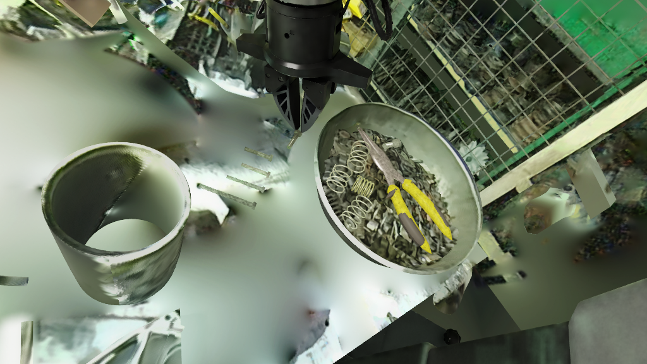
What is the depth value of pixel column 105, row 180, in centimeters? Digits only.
29.1
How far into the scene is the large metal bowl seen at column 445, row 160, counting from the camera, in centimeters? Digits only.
55.1
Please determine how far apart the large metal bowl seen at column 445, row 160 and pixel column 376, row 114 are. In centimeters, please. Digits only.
12.8
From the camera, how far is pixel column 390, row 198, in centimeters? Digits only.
46.8
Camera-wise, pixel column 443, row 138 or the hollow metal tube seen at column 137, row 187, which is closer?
hollow metal tube seen at column 137, row 187
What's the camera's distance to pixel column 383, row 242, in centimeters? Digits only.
44.3
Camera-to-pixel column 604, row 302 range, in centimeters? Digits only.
42.0
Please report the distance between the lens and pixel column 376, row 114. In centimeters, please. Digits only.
53.3
